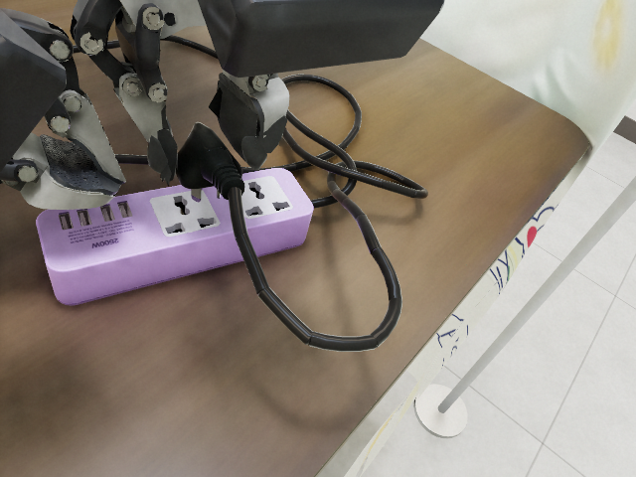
Let me know the depth of the black power cord at (350, 173). Tell me briefly. -> 0.355 m from the camera.
Can you tell if point (359, 294) is closer to the camera than point (264, 70)? Yes or no? -> No
So how far is the black power cord at (350, 173) from point (264, 70)? Tell me briefly. -> Just about 0.209 m.
Note to self: check how much farther point (465, 404) is from the camera than point (145, 37). Tell me briefly. -> Looks like 0.927 m.
For this image, determine the depth of point (455, 443). Answer in a sentence. -> It's about 1.065 m away.
